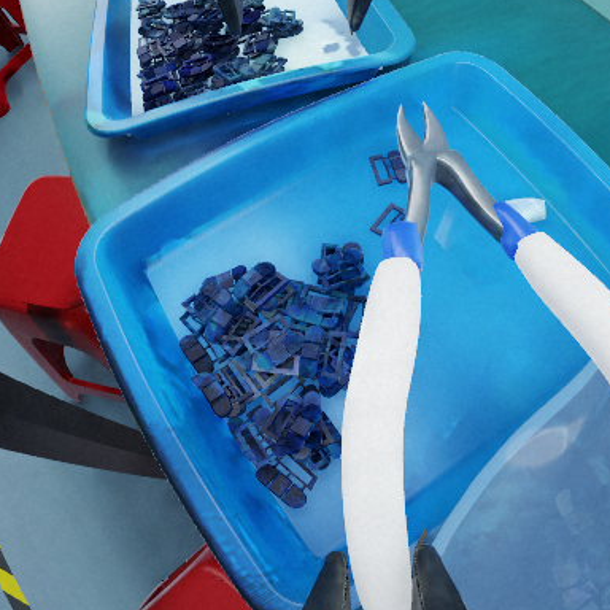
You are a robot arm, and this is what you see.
Could you estimate how far the surface at (116, 582) is from the camera?
about 87.0 cm
How far away from the viewer does the surface at (596, 274) sit?
about 28.0 cm
Say the depth of the surface at (54, 348).
about 95.6 cm
Is the blue tray at (100, 89) or the surface at (42, 493) the nearer one?
the blue tray at (100, 89)
At what distance from the camera does the surface at (542, 37) appear?
about 38.8 cm
How far into the scene is the surface at (440, 18), counting from the camera?
about 40.2 cm
depth of the surface at (399, 451)
about 9.3 cm
